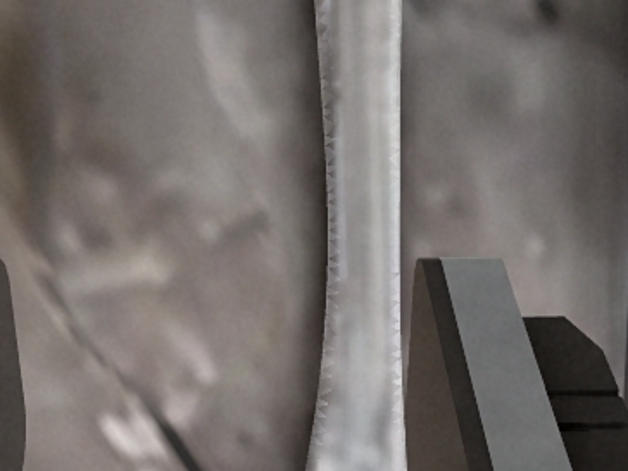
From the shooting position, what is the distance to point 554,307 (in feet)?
0.667

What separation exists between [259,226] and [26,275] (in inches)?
1.44

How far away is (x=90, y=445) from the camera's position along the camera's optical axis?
0.664 ft

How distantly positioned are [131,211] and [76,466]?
0.040 m

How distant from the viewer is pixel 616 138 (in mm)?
204

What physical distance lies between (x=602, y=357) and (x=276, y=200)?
10.5 cm

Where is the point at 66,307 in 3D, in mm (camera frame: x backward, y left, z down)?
(-202, 38, 11)

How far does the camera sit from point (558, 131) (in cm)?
20.3

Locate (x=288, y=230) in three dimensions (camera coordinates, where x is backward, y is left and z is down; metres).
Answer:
(-0.203, 0.004, -0.001)

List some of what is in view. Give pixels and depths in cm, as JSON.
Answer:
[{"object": "silver combination wrench", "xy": [356, 50], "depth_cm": 19.6}]

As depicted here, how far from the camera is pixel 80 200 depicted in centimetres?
20.2

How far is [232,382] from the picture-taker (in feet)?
0.665

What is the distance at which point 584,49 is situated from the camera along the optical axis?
204 mm

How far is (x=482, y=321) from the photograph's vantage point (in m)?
0.100
